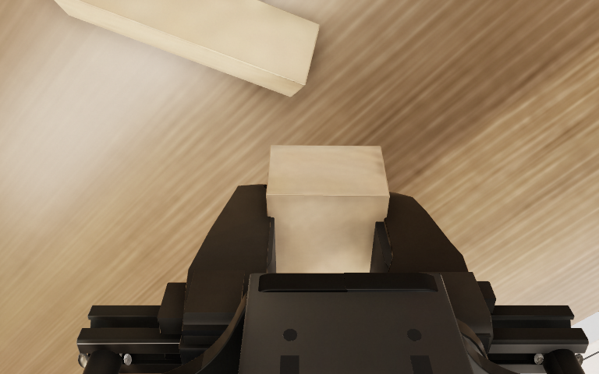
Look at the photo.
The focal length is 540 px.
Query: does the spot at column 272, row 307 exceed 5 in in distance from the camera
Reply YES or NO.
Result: NO
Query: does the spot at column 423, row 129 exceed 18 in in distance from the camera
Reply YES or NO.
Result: NO
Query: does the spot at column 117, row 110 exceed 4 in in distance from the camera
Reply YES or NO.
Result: YES
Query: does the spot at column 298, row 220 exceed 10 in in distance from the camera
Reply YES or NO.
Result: NO
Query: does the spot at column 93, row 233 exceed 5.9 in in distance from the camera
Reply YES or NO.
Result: YES
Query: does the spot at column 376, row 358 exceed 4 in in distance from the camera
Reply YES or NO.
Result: NO
